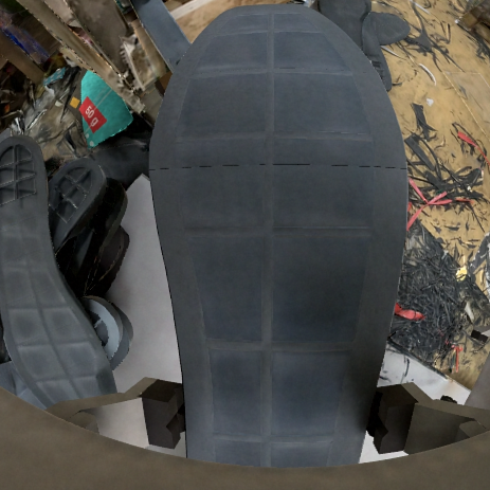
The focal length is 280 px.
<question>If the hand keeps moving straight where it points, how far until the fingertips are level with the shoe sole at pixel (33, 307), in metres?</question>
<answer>roughly 0.083 metres</answer>
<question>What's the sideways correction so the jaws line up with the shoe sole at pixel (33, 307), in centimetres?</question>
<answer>left by 21.0 centimetres</answer>
